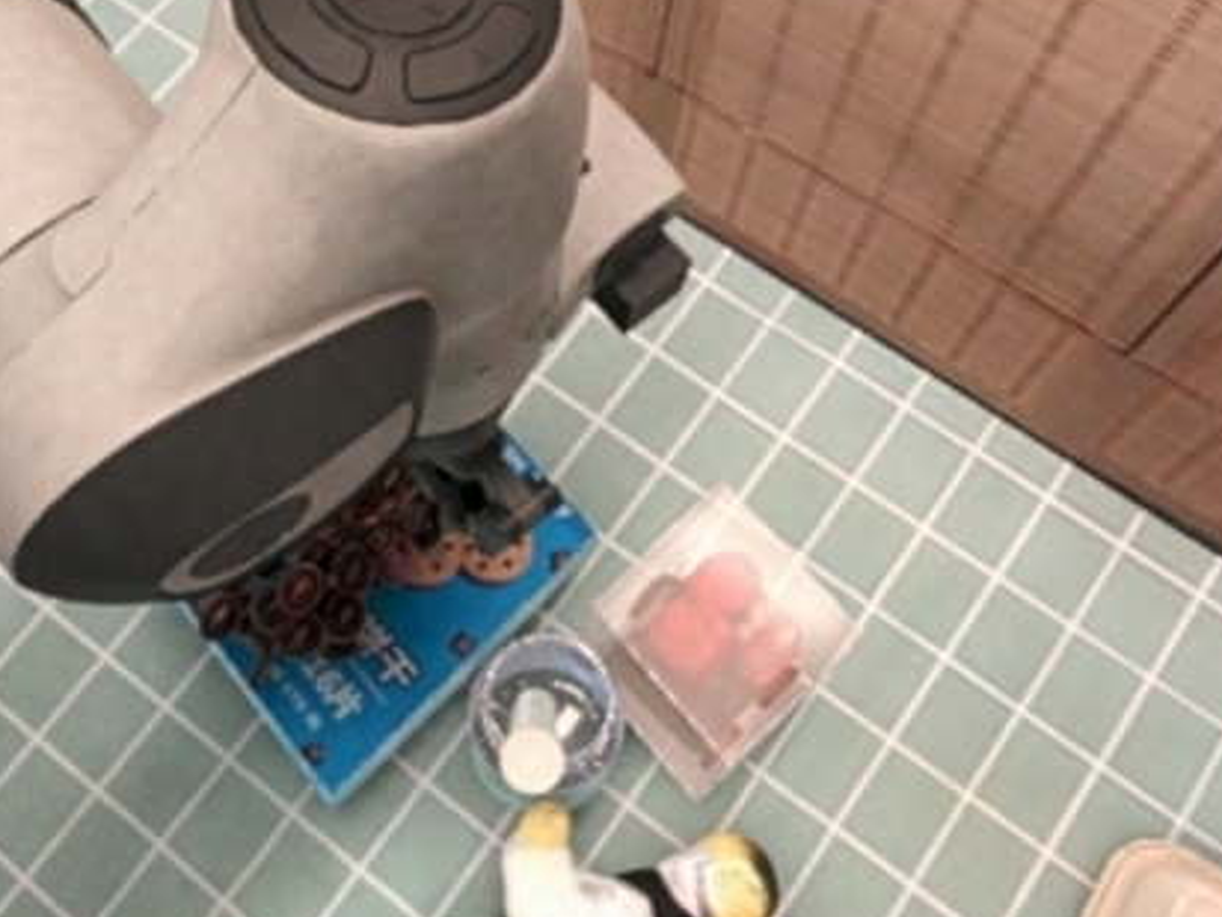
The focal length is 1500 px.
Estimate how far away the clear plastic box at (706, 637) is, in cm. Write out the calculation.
True size ≈ 8.5 cm
Edges: (631, 558), (782, 717)
Size in the image = √((782 - 631)² + (717 - 558)²) = 219 px
Distance from the camera = focal length · true size / size in the image = 1500 · 8.5 / 219 = 58.2 cm
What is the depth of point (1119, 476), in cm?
146.2
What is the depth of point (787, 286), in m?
0.779
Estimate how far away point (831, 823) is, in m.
0.671
